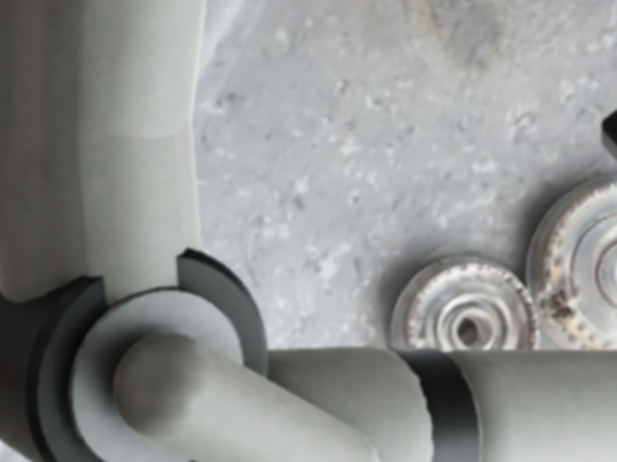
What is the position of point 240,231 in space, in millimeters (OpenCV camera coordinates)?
(-32, 0, 1479)

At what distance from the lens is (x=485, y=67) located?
1.513m

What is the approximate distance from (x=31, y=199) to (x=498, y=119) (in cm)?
54.5

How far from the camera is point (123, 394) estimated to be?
39.42 inches

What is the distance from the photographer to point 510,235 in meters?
1.512

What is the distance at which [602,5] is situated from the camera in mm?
1530

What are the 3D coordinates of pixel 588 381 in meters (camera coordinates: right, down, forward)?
(0.100, 0.054, 1.127)

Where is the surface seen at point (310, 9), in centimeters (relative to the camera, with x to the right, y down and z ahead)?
(0.1, -10.5, 149.3)

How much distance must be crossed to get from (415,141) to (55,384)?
524mm

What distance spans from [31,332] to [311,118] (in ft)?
1.647

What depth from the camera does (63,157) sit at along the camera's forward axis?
99.2 cm

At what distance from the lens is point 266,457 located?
3.353 ft

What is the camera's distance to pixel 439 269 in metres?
1.491

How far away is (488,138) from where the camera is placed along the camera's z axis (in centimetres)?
151.2

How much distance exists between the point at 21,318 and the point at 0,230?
0.096 feet

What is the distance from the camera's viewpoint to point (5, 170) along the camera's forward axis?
1.004 m
